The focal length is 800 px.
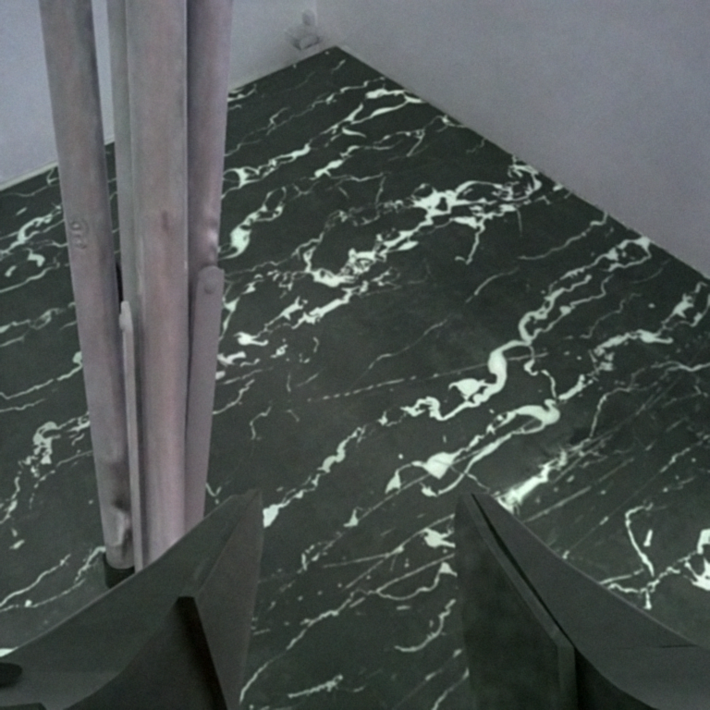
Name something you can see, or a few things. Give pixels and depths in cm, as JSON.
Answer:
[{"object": "folded tripod", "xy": [169, 301], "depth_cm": 22.2}]

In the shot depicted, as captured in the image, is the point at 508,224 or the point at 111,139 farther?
the point at 111,139

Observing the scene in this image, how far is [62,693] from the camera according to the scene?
2.64 inches

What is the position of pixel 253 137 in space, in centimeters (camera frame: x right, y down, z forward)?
(-8.8, -19.0, 69.6)

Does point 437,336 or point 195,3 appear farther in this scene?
point 437,336

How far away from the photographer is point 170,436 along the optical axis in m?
0.253

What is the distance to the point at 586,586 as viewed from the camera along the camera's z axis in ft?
0.323

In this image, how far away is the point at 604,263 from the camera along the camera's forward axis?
0.584 meters

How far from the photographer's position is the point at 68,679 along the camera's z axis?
2.84 inches

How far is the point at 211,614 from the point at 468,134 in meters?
0.640

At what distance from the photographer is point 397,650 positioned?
0.405 meters

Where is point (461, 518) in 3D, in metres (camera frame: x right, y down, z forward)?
(0.019, 0.029, 0.140)

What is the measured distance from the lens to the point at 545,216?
2.032 ft

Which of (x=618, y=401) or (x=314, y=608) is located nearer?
(x=314, y=608)

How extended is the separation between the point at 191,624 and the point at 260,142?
63.3 centimetres

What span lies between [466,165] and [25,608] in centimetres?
46.2

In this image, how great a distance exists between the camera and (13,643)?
412 millimetres
